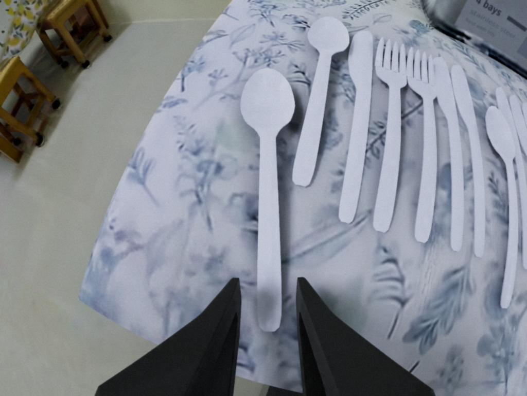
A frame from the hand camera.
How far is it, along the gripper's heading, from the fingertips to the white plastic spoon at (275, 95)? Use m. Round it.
0.09 m
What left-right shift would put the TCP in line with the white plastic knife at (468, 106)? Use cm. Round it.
right: 16 cm
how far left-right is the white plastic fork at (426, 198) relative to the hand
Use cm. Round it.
right: 9 cm
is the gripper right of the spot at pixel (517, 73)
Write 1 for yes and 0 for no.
0
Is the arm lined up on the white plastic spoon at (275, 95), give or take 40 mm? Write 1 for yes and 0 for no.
0
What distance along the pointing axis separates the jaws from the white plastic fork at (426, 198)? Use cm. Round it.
4 cm
